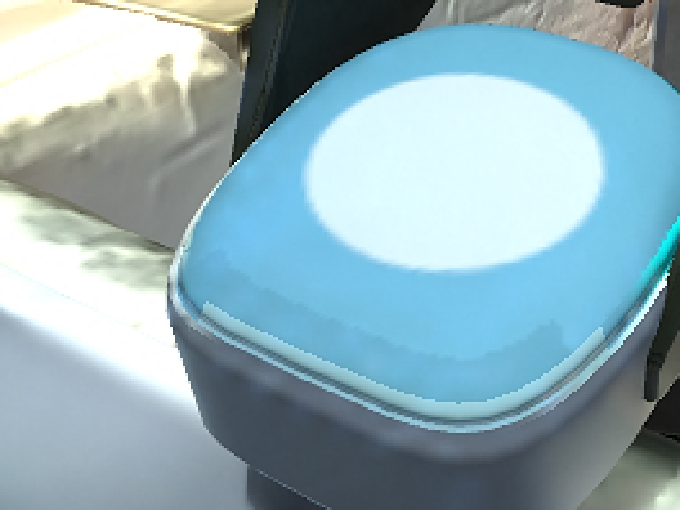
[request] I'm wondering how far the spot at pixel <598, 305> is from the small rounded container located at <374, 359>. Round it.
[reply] 3 cm
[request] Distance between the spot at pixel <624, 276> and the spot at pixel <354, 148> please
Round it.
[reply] 5 cm
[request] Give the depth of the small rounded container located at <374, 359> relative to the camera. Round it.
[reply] 14 cm
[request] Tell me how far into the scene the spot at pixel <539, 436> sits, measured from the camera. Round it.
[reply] 14 cm
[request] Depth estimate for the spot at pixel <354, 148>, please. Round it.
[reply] 17 cm
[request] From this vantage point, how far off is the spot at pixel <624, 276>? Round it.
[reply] 14 cm
